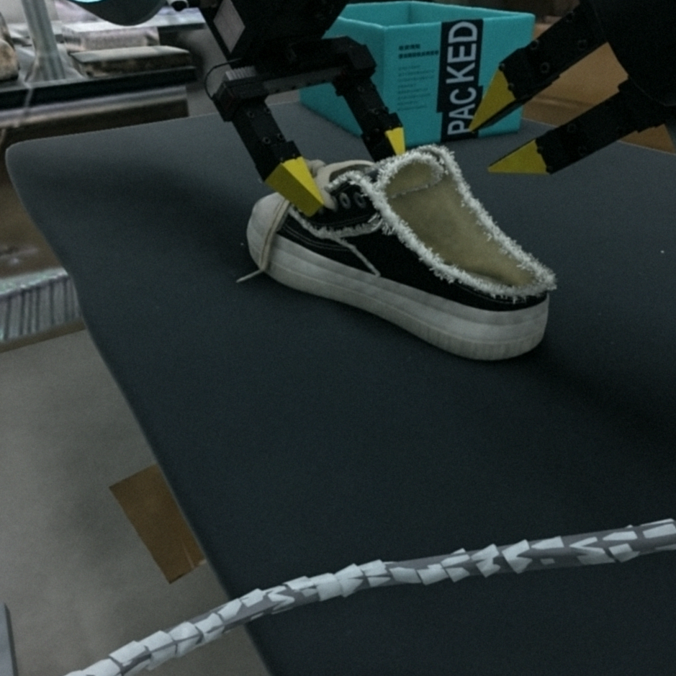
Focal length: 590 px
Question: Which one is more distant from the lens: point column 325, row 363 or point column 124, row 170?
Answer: Point column 124, row 170

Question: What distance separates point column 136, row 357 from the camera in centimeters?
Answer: 39.8 cm

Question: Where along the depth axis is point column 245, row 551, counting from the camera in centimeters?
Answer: 26.3 cm

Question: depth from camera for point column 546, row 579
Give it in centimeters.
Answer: 24.6 cm

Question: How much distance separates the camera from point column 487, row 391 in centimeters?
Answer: 35.4 cm

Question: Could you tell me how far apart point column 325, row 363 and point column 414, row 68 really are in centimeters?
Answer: 51.9 cm

